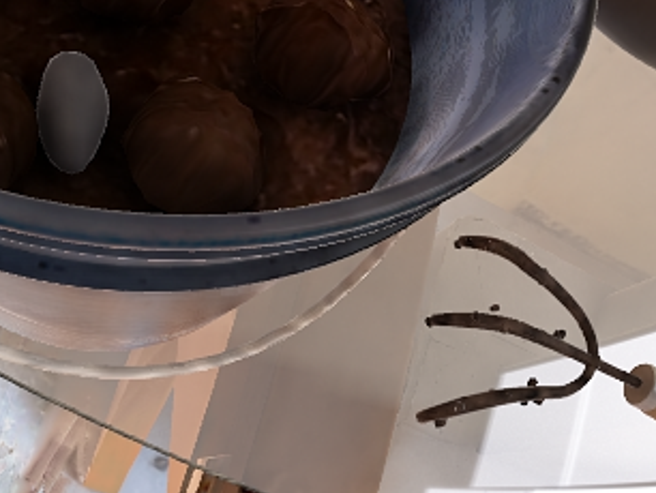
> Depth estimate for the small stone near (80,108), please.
5.1in
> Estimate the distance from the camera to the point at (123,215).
2.7in
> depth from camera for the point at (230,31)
6.3in
